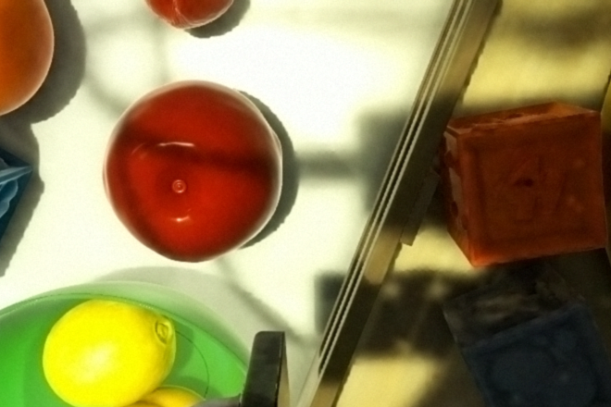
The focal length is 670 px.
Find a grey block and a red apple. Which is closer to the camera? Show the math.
Grey block: at (529, 352), depth ≈ 27.8 cm
Red apple: at (199, 162), depth ≈ 24.6 cm
Depths: 24.6 < 27.8
Closer to the camera: red apple
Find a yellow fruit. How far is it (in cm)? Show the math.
Pixel: (85, 372)
Endpoints: (44, 346), (172, 367)
Apparent size = sqrt((172 - 44)^2 + (367 - 346)^2) = 130 px
Real size ≈ 5.8 cm
Distance = focal length * real size / apparent size = 670 * 5.8 / 130 = 29.9 cm
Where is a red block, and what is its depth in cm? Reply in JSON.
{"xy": [514, 206], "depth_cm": 26.2}
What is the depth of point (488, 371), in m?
0.283
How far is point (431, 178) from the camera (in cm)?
26.1
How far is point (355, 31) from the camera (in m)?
0.296
